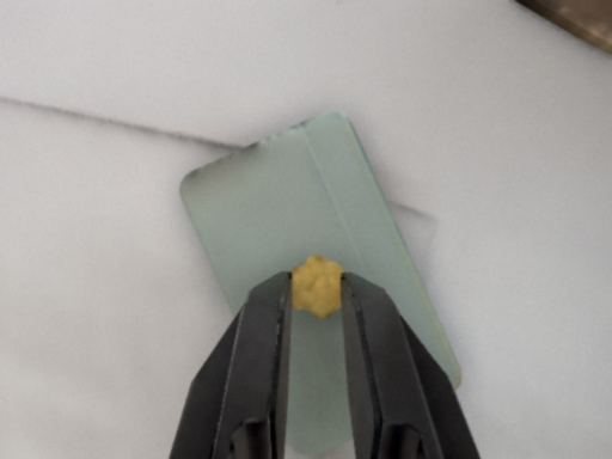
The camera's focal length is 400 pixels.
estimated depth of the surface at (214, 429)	6.3 cm
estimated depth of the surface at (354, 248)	11.6 cm
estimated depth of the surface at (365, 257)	11.6 cm
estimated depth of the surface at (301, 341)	11.6 cm
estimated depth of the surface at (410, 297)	11.6 cm
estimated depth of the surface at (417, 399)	6.0 cm
